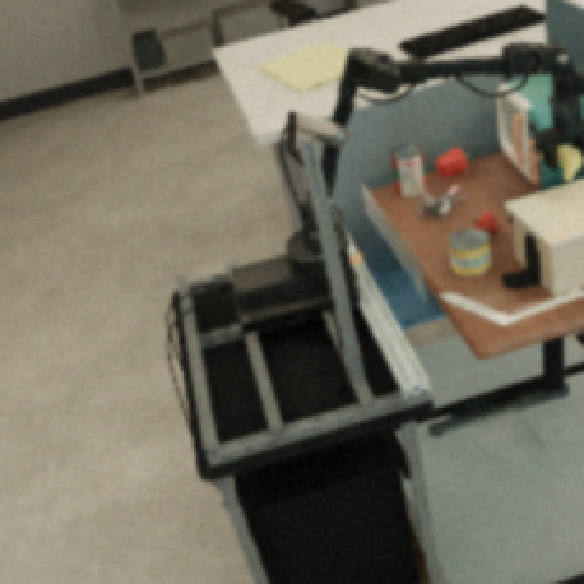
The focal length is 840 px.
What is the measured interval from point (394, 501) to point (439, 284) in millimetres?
359

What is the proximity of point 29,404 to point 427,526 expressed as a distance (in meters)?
1.532

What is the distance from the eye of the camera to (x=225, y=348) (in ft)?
4.568

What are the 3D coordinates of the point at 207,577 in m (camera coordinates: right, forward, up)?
(-0.183, 1.789, -0.623)

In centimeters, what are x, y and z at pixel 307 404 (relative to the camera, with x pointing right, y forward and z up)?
(2.3, 122.6, -16.7)

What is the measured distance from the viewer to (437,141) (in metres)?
1.727

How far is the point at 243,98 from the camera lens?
2.122m

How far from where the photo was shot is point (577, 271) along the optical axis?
1251mm

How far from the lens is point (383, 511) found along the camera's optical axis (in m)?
1.338

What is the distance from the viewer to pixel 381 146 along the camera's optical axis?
1706 mm

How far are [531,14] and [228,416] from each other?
143.6 centimetres

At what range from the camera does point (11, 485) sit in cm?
218.7

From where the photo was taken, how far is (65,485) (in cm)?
214.1

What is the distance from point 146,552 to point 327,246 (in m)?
1.116
